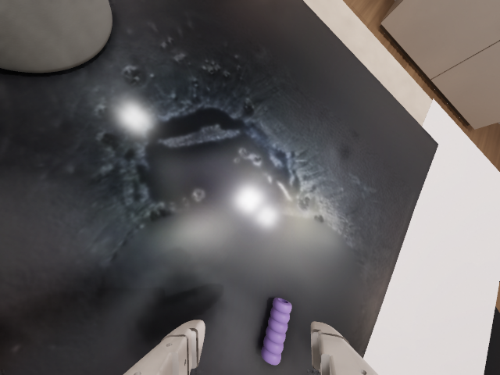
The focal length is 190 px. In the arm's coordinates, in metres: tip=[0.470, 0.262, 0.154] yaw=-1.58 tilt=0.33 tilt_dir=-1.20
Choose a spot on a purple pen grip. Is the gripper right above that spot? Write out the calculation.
Purple pen grip: pixel (275, 347)
Going straight down, the gripper lands at: (216, 275)
Gap right in the image ≈ 0.037 m
Gap up in the image ≈ -0.044 m
Image right, in the arm's axes = (cos(yaw), sin(yaw)) = (cos(-1.58), sin(-1.58)) = (-0.009, -1.000)
Image up, in the arm's axes = (-sin(yaw), cos(yaw)) = (1.000, -0.009)
Move = gap right · image right + gap up · image up = 0.037 · (-0.009, -1.000) + (-0.044) · (1.000, -0.009) = (-0.044, -0.037) m
Target = tip + move = (0.470, 0.262) + (-0.044, -0.037) = (0.426, 0.225) m
Distance to move = √((-0.044)² + (-0.037)²) = 0.057 m
Lined up (within 0.02 m)? 0.057 ≥ 0.02, so no
